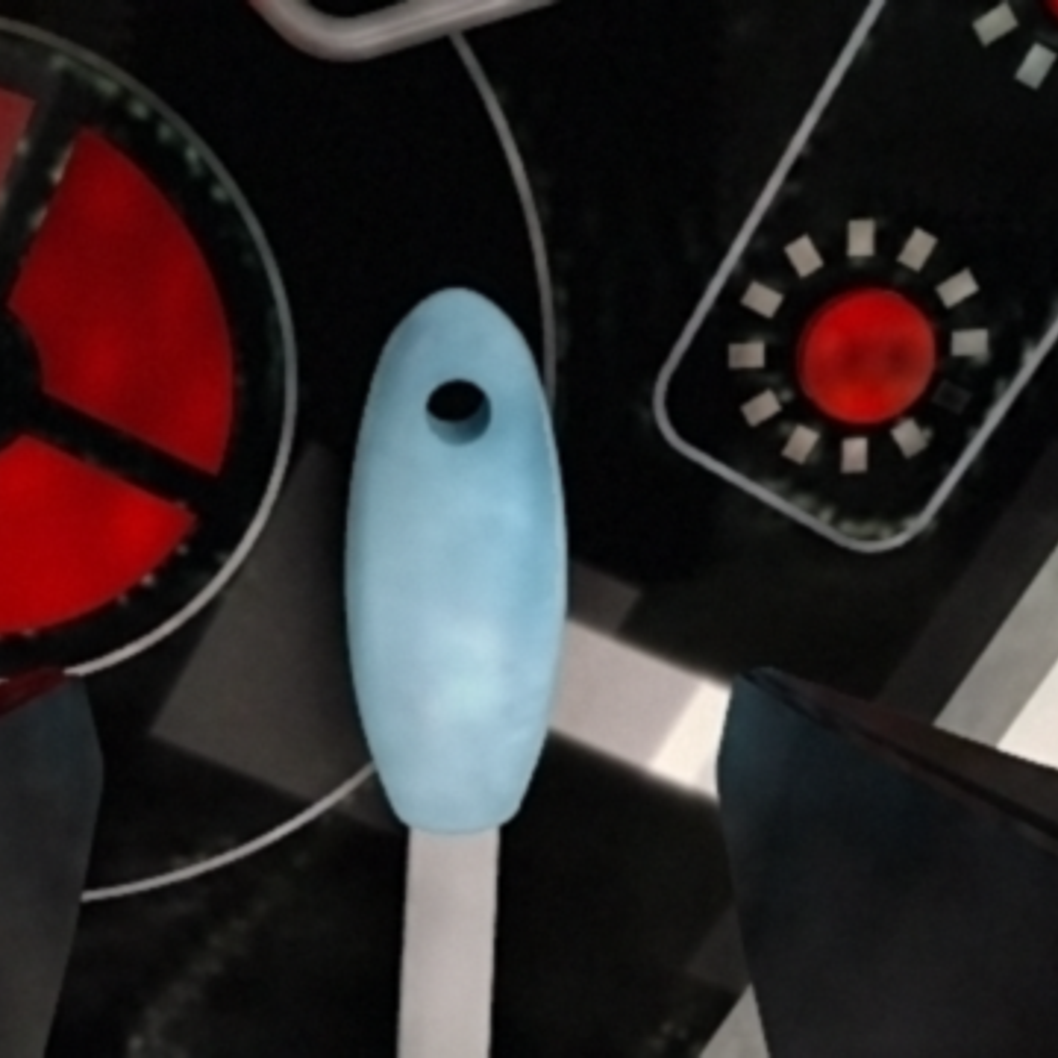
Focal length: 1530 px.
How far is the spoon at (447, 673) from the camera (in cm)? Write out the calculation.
Real size ≈ 1.8 cm
Opposite edges: (353, 673), (558, 673)
Size in the image = 558 - 353 = 205 px
Distance from the camera = focal length · real size / size in the image = 1530 · 1.8 / 205 = 13.4 cm
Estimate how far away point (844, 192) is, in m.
0.13
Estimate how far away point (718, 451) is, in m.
0.14
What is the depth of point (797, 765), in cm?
8.8
